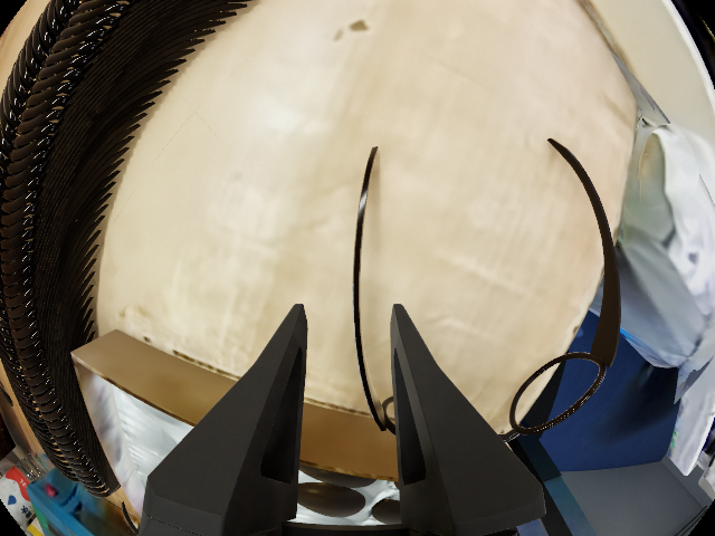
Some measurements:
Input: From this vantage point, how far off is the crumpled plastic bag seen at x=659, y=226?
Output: 0.111 meters from the camera.
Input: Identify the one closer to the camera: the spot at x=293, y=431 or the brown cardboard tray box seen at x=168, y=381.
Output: The spot at x=293, y=431 is closer to the camera.
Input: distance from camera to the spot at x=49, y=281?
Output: I'd say 0.115 meters.
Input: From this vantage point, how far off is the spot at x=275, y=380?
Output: The depth is 0.067 meters.
